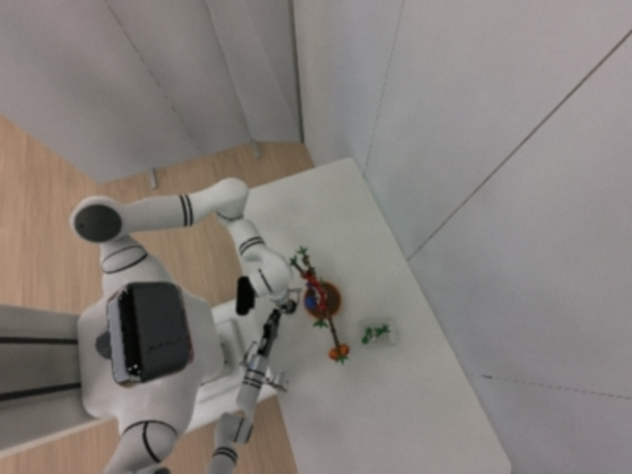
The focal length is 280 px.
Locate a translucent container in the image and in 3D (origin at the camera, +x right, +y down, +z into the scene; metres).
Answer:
(385, 339), at (0.235, 0.348, 0.956)

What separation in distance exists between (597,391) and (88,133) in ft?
7.84

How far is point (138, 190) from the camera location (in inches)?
80.84

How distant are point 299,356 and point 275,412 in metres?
0.82

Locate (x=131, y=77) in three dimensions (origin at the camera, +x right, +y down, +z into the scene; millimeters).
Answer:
(-984, -850, 1467)

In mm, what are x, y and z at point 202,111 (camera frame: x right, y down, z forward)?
(-739, -814, 1800)

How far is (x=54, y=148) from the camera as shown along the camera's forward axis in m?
1.70

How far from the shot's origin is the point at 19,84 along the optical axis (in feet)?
4.38

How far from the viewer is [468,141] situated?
0.57 metres

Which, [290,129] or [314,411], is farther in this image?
[290,129]

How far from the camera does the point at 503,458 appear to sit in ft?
2.73

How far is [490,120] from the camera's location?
50.2 cm

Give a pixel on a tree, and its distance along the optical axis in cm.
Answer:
(333,299), 97.3 cm

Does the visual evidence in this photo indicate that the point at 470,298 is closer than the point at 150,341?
No

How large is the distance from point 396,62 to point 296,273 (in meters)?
0.72

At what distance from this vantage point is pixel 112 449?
4.796 ft

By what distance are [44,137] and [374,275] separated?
6.702 feet

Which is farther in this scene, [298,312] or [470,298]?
[298,312]

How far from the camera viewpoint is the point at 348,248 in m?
1.08
